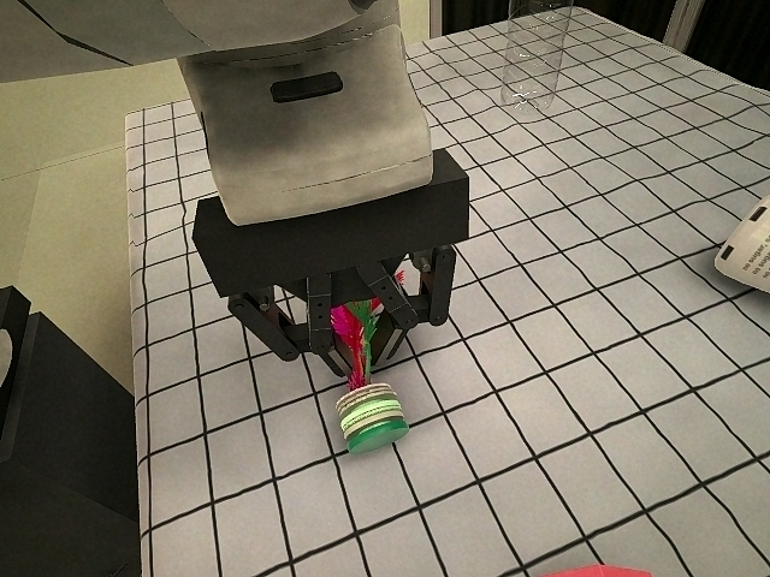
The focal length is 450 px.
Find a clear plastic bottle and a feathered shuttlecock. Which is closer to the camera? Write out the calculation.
Clear plastic bottle: at (533, 47), depth ≈ 46.8 cm
Feathered shuttlecock: at (375, 430), depth ≈ 25.2 cm
Compare the depths: 25.2 < 46.8
Answer: feathered shuttlecock
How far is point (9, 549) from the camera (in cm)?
38.9
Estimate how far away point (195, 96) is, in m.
0.153
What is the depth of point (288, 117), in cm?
13.0
